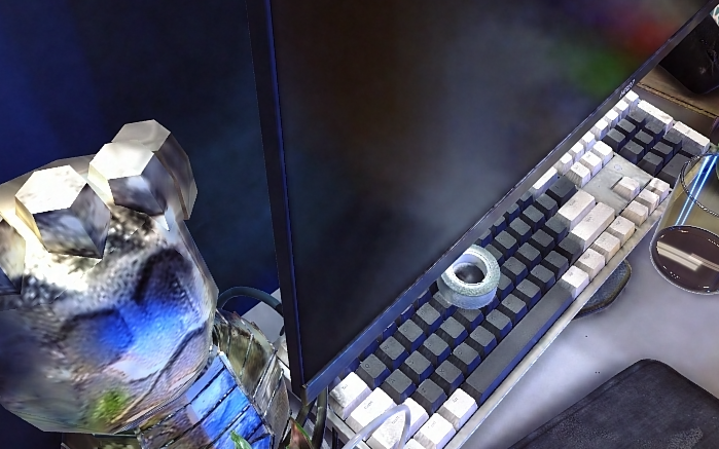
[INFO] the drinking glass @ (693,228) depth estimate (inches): 20
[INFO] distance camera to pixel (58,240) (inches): 9
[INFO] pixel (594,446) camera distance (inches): 17
